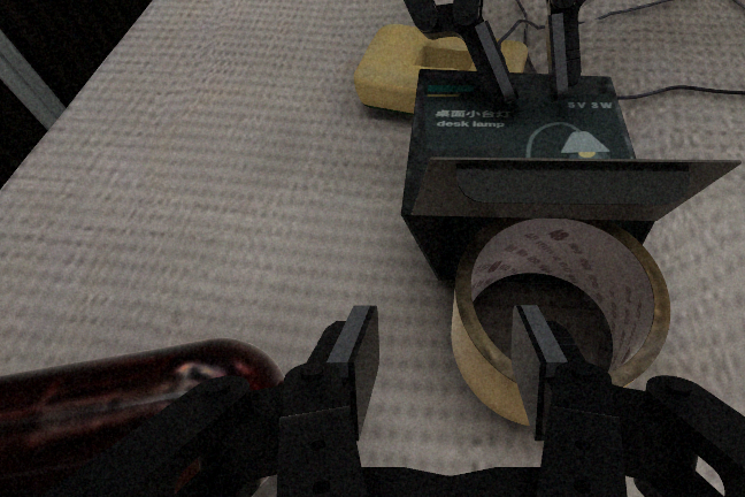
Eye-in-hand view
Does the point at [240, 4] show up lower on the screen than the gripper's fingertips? No.
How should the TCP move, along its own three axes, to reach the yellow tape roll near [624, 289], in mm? 86mm to the right, then 14mm down, then 78mm forward.
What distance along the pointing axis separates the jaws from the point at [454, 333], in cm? 7.0cm.
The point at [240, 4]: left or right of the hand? Left.
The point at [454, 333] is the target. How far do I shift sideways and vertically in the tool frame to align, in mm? 5mm to the right, then 32mm down.
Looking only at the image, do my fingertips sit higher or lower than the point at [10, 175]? Lower.
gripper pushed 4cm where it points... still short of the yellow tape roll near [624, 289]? Yes.
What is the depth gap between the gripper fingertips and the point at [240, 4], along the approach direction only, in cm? 34.3cm.
